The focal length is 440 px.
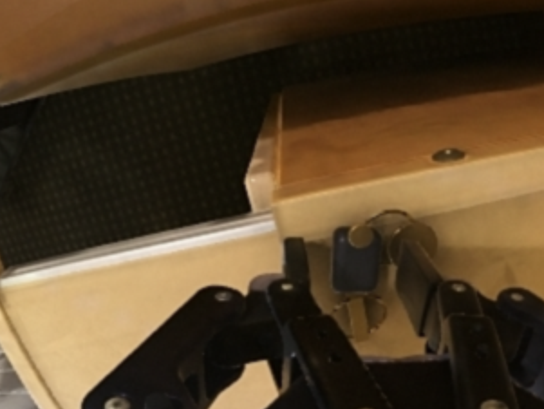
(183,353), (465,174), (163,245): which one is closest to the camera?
(183,353)

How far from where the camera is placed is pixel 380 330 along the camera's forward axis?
196mm

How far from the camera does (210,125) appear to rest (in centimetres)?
90.6

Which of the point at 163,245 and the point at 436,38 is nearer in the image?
the point at 163,245

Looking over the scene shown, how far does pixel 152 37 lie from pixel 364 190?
0.12 metres

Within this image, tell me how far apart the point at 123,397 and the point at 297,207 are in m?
0.11

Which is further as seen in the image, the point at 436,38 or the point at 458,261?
the point at 436,38

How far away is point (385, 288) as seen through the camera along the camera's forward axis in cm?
18.8

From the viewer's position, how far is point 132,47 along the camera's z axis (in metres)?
0.20

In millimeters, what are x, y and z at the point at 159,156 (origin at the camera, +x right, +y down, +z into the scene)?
(-244, -106, 930)

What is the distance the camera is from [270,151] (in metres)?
0.29

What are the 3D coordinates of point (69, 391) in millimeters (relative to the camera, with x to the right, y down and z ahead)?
(-144, 130, 266)

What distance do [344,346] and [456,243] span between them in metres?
0.11

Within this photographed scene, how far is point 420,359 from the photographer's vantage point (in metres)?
0.10

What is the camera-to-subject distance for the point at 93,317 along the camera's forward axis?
244 mm

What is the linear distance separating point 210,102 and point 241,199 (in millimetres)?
223

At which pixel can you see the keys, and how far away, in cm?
(353, 247), 16.8 cm

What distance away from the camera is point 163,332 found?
0.329 feet
